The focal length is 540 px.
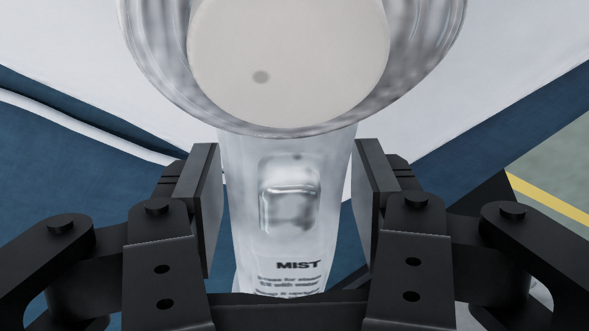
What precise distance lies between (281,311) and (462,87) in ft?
0.771

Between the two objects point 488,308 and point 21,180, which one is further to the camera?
point 21,180

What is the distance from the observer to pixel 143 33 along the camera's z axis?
8.3cm

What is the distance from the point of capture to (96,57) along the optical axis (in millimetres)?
262

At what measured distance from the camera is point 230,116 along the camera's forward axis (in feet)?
0.317

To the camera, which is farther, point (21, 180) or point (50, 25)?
point (21, 180)

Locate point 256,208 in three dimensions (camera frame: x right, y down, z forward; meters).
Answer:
(-0.010, 0.011, 0.138)

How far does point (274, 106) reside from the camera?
8.5cm

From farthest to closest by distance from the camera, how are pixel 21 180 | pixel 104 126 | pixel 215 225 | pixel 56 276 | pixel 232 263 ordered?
pixel 232 263 > pixel 21 180 > pixel 104 126 > pixel 215 225 > pixel 56 276

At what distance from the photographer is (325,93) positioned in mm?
84

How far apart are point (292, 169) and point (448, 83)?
0.191 meters

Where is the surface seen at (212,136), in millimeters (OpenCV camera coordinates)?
(-46, -16, 309)

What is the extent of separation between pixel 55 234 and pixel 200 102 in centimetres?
4.1

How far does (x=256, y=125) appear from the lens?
0.099 m

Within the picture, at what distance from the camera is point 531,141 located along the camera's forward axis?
333 mm

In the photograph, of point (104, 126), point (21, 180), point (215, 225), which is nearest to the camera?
point (215, 225)

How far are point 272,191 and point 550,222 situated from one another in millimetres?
57

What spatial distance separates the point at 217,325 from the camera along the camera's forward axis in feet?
0.270

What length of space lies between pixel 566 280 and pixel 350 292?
36 mm

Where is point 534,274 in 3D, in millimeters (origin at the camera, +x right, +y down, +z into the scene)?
(43, 19, 98)

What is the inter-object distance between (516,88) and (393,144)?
7.4 centimetres

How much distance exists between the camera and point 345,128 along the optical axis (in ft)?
0.403

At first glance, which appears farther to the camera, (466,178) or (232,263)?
(232,263)
